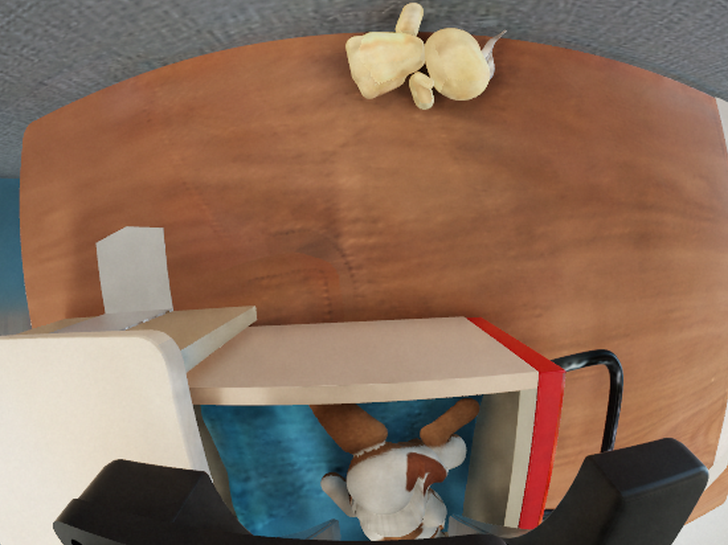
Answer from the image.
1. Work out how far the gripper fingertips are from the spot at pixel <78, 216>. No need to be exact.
24 cm.
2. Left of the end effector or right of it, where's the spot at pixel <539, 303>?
Right.
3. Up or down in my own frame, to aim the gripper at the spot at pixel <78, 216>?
Up.
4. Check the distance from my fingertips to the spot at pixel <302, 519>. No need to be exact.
4 cm.
